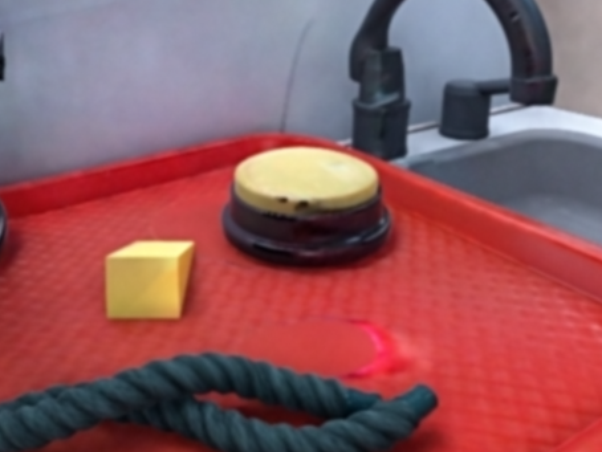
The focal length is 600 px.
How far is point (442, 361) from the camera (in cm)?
21.5
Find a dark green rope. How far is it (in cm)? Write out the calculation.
Location: (130, 400)
Opposite edges: (5, 400), (421, 420)
Size in the image = sqrt((421 - 5)^2 + (420 - 400)^2) = 416 px
Real size: about 12.9 cm
Depth = focal length * real size / size in the image = 600 * 12.9 / 416 = 18.6 cm
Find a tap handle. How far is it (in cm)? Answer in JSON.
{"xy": [472, 118], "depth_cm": 45.5}
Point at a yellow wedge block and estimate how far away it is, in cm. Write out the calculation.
Location: (135, 288)
Opposite edges: (106, 279), (186, 279)
Size in the image = 186 - 106 = 80 px
Real size: about 3.6 cm
Depth = focal length * real size / size in the image = 600 * 3.6 / 80 = 27.0 cm
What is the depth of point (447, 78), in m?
0.51
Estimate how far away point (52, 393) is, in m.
0.19
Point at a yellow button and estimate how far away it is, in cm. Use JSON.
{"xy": [296, 219], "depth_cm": 27.5}
